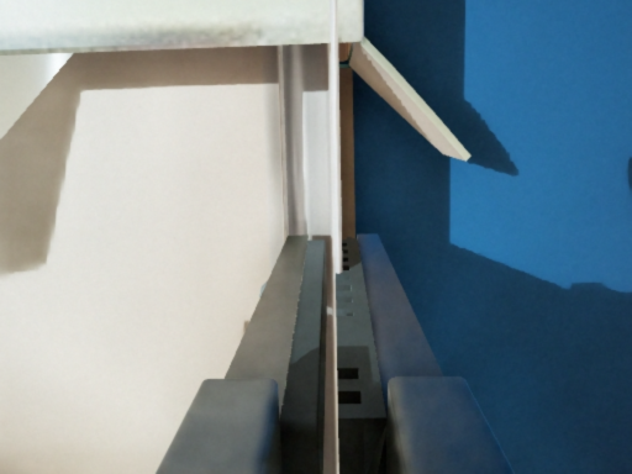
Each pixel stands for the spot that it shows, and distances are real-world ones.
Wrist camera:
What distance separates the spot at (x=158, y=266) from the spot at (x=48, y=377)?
roughly 0.030 m
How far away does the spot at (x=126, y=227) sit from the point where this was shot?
roughly 0.098 m
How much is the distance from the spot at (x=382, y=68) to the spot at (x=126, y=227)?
roughly 0.052 m
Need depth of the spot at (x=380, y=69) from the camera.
roughly 0.078 m
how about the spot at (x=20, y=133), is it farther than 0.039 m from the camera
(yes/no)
yes
